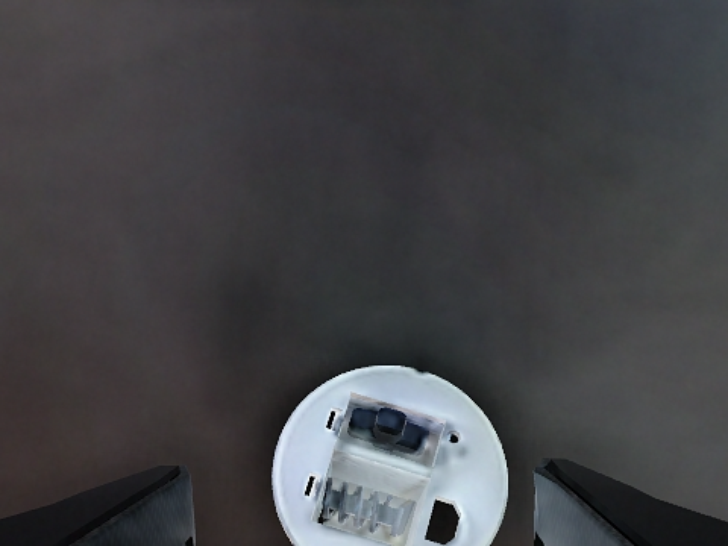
I'm checking: the spot at pixel (595,405) further than 3 inches from the camera? Return a boolean. Answer: True
I'm checking: the spot at pixel (160,399) further than 10 inches from the camera? Return a boolean. Answer: False
I'm checking: the spot at pixel (156,23) further than 3.7 inches from the camera? Return a boolean. Answer: True
